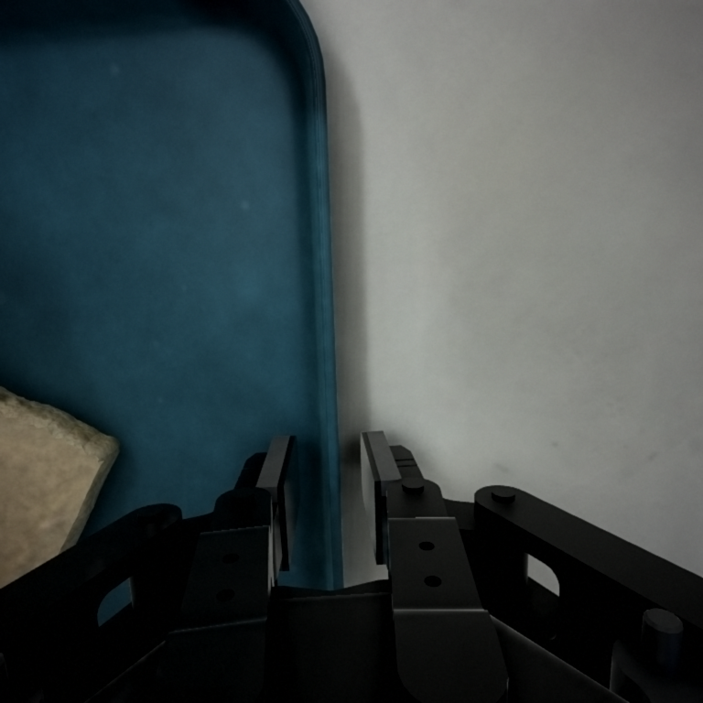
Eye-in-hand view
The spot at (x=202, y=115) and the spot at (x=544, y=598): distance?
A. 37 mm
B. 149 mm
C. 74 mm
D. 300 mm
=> B.
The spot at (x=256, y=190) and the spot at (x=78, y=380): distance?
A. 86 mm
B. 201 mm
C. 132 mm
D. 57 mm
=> A.
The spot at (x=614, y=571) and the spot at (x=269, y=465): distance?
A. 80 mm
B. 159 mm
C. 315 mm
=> A.
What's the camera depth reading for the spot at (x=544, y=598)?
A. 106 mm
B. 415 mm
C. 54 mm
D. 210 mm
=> A.
